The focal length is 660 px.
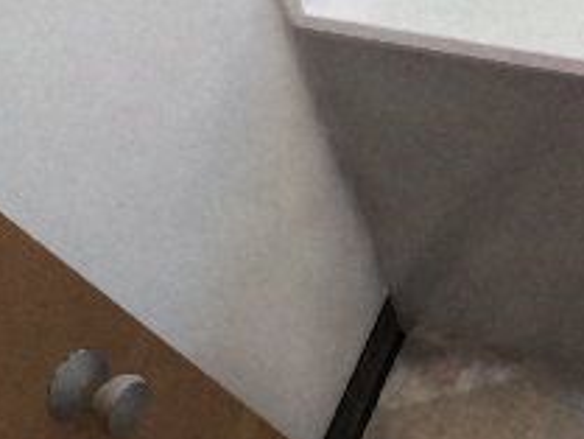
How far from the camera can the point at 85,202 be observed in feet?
1.78

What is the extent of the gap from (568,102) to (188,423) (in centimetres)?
48.8

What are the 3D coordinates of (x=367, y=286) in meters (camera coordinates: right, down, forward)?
(0.141, 0.128, 1.193)

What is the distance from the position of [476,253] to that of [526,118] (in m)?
0.33

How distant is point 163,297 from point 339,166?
38.5 centimetres

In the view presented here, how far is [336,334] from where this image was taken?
1115 mm

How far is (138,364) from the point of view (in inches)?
20.92

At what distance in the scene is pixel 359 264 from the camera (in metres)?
1.12

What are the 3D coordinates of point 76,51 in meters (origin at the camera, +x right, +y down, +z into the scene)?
(-0.153, -0.117, 0.505)

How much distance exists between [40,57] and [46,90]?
0.074ft

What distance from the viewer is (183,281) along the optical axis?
2.241 feet

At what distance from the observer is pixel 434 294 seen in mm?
1187

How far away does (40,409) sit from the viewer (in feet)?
1.47

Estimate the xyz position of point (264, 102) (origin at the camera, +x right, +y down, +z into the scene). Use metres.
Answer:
(-0.028, -0.122, 0.740)

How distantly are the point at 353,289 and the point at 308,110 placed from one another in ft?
1.32

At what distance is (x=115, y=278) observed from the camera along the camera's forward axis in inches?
23.36

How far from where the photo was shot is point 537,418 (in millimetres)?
1258
